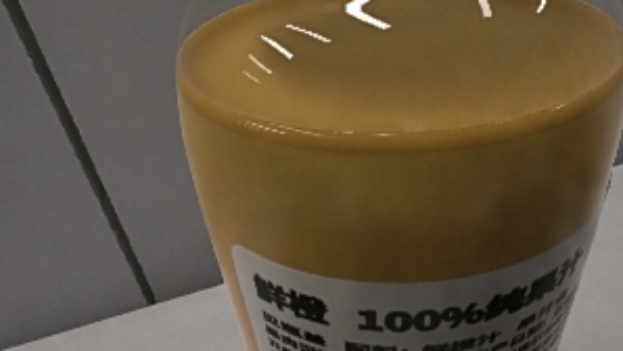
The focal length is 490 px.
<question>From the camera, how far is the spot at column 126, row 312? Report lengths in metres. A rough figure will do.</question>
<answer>0.23 m</answer>
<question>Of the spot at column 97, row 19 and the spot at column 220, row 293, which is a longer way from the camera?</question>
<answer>the spot at column 220, row 293</answer>
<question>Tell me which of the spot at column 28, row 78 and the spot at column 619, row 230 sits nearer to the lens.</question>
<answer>the spot at column 28, row 78</answer>
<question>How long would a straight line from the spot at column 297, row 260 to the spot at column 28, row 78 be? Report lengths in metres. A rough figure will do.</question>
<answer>0.16 m</answer>
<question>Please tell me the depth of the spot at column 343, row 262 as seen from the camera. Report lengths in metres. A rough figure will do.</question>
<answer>0.04 m</answer>
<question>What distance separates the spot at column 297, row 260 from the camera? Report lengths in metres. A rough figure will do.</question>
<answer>0.05 m</answer>
